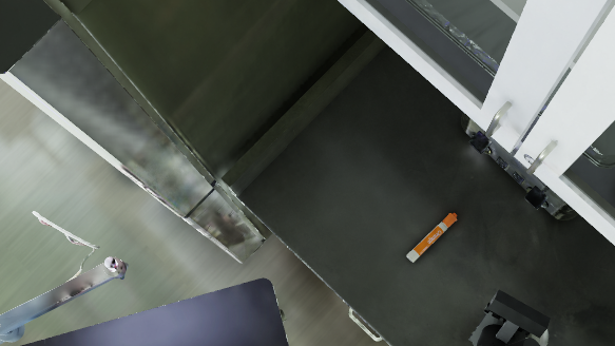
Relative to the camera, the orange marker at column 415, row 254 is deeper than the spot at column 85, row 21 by 77 cm.
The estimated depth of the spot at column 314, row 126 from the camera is 180 cm.
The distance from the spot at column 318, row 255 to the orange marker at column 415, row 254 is 18 cm.
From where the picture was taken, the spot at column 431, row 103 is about 179 cm away.
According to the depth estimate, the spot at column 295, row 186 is 178 cm from the camera.
